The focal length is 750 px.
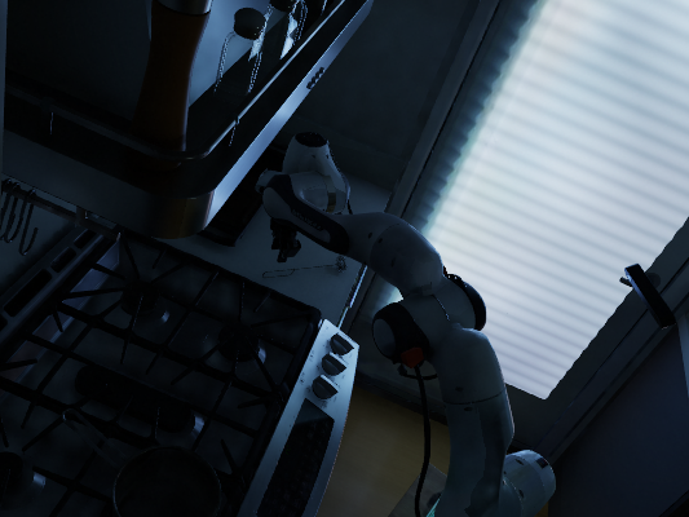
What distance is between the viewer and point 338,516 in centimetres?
244.2

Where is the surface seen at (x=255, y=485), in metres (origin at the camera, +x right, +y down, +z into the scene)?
(-0.163, 0.415, 1.369)

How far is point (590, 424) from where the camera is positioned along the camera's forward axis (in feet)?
8.703

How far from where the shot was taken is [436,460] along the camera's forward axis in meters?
2.735

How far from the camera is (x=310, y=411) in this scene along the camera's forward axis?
1.557 metres

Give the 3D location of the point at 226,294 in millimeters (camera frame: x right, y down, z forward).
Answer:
(-275, 83, 1755)

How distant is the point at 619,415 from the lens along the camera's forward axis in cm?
246.5

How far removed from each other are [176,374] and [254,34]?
971mm

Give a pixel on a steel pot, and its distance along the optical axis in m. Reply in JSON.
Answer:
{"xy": [173, 471], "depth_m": 1.280}

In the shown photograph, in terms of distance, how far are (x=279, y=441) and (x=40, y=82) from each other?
913 millimetres

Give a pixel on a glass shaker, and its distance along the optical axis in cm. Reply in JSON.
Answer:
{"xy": [239, 57], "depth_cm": 77.8}

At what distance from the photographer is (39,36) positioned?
0.727 meters

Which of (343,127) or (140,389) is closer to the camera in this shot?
(140,389)

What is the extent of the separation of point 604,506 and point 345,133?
1396mm

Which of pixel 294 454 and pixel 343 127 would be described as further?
pixel 343 127

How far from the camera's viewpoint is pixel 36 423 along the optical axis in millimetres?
1398

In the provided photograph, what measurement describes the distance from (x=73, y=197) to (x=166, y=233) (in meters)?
0.090

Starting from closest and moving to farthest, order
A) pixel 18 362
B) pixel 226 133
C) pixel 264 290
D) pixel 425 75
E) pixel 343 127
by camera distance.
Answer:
pixel 226 133
pixel 18 362
pixel 264 290
pixel 425 75
pixel 343 127

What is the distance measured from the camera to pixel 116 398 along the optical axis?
1.448 meters
